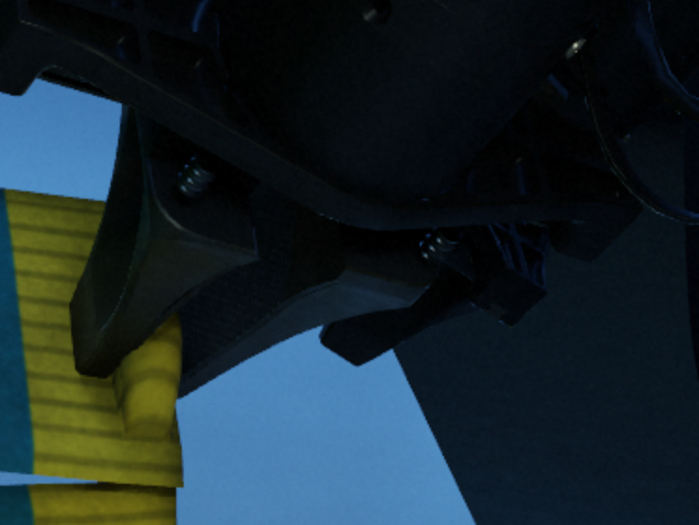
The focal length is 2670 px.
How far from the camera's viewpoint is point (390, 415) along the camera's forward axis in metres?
1.605

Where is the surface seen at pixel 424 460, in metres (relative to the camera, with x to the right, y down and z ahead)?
(0.043, 0.113, 1.521)

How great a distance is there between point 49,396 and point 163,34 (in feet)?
0.316

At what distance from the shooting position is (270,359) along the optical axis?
67.12 inches

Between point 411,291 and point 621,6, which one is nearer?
point 411,291

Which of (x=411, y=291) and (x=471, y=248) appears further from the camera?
(x=471, y=248)

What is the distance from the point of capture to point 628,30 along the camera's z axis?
91.5cm

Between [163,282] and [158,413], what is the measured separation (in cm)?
3.7

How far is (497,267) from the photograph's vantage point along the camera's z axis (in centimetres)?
91.5

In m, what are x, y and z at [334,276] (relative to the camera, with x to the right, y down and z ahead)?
(-0.003, 0.003, 0.530)

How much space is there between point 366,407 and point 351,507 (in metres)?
0.197

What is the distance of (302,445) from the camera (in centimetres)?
152.6

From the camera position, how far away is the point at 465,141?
50.4 cm

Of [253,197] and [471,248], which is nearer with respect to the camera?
[253,197]

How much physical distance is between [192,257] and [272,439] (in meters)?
1.012

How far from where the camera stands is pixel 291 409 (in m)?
1.596

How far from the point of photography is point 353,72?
1.606 ft

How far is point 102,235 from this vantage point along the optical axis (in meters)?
0.569

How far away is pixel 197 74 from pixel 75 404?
0.090 m

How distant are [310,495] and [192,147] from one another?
0.927m

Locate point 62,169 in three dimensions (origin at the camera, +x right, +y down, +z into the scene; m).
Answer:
(-0.240, -0.078, 2.235)
